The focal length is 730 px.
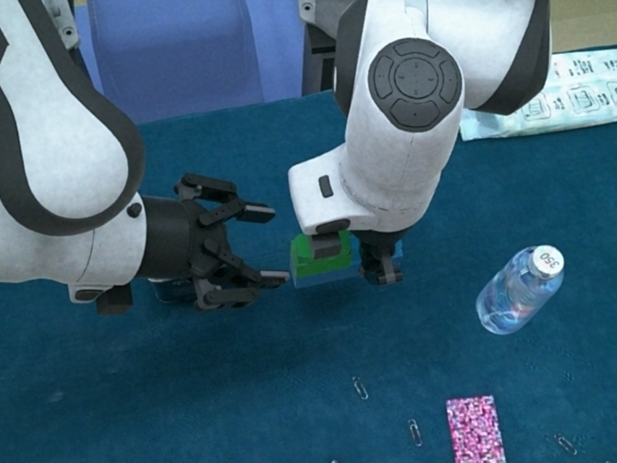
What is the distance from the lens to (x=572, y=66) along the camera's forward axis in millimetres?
1038

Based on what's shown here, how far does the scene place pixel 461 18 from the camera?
58.1cm

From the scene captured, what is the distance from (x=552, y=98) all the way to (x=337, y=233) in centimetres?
51.0

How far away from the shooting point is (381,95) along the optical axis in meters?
0.52

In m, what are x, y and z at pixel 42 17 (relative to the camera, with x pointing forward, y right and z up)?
(0.441, -0.160, 0.129)

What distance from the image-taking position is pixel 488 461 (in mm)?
821

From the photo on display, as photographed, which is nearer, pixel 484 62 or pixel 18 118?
pixel 18 118

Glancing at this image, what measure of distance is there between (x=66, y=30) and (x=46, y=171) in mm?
649

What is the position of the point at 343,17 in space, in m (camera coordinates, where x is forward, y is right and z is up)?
(0.602, 0.029, 0.178)

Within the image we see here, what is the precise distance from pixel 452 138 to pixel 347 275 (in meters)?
0.32

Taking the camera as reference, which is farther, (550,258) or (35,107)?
(550,258)

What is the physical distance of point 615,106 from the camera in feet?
3.32

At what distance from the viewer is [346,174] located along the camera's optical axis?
62.3 centimetres

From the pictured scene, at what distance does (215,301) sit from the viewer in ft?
2.17

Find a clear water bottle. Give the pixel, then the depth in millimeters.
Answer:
[512,287], 765 millimeters

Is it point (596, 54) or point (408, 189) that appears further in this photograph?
point (596, 54)

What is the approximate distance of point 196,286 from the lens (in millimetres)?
674

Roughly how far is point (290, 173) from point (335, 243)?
7.6 centimetres
